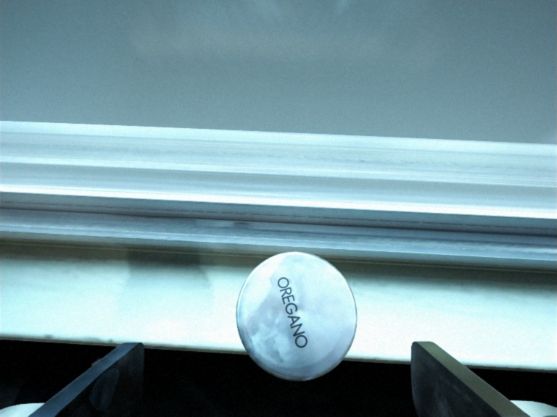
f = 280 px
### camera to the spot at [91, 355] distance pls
56cm

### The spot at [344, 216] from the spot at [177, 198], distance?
10cm

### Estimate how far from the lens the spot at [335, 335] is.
10cm

